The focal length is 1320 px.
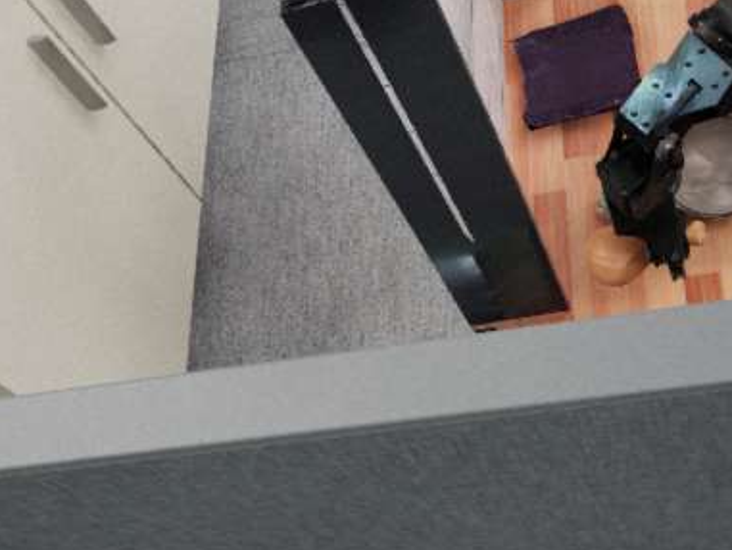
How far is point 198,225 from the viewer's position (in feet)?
6.255

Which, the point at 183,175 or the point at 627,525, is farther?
the point at 183,175

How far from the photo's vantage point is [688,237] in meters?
0.991

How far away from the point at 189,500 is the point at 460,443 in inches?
8.94

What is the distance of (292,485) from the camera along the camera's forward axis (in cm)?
96.3

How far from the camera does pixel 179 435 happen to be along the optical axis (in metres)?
0.895

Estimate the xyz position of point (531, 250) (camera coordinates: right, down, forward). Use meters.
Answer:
(0.126, -0.018, 1.003)

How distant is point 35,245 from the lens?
1.487 m

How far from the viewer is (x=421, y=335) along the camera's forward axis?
5.784 ft

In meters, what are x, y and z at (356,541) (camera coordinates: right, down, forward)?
(-0.007, 0.215, 1.084)

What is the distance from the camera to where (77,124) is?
1613 millimetres

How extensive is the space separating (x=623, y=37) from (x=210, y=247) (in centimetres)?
91.3

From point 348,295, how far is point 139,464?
3.015 feet

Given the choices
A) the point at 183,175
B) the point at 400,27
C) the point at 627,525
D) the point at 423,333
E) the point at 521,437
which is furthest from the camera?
the point at 183,175

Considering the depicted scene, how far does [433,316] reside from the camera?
1.770 m

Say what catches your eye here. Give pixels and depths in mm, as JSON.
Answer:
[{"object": "dark purple cloth", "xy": [602, 41], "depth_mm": 1176}]

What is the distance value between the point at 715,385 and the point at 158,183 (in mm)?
1139

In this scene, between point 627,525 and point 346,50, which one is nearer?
point 346,50
